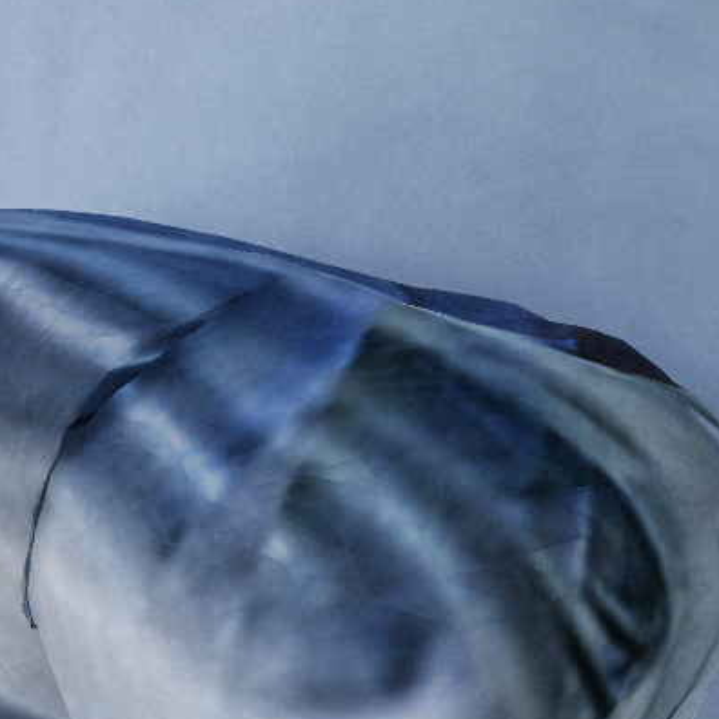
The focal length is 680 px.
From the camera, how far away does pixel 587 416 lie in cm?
7.3

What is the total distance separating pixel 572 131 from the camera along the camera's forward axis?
162 millimetres

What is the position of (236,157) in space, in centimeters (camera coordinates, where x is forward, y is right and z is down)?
(23.0, -4.3, -7.1)

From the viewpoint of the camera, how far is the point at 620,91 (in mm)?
152

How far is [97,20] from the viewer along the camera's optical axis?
0.860 feet

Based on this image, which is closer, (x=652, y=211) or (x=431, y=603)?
(x=431, y=603)

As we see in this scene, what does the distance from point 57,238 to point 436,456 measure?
0.10 meters

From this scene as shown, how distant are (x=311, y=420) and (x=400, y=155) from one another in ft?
0.46

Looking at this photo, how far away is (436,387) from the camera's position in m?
0.07

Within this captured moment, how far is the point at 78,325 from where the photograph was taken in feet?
0.30

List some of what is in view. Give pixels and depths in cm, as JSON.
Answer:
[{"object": "striped cloth", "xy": [322, 522], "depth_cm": 6.0}]

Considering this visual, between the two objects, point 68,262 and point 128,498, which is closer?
point 128,498

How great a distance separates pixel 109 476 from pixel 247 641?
0.03m

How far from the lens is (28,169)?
1.014 feet

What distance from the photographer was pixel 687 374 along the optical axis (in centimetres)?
15.6

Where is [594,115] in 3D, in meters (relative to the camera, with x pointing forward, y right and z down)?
(0.157, 0.056, -0.063)

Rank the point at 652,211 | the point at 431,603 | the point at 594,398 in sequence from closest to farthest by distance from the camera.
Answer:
1. the point at 431,603
2. the point at 594,398
3. the point at 652,211

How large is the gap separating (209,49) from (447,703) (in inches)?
9.30
